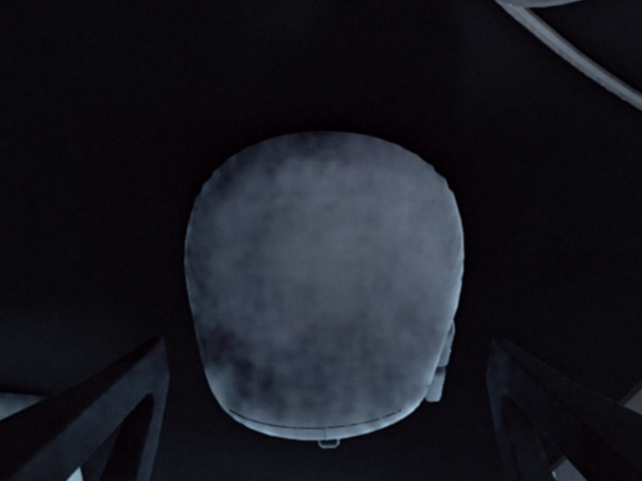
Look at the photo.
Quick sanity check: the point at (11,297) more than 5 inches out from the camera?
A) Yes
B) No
A
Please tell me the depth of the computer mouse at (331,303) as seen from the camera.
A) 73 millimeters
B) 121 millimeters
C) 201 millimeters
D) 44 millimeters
B
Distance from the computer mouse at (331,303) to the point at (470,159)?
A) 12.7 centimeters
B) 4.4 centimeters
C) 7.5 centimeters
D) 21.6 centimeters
B
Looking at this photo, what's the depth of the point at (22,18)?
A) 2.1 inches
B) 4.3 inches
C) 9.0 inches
B
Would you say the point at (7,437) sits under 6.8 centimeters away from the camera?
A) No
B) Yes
A
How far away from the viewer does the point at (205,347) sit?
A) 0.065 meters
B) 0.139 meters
B
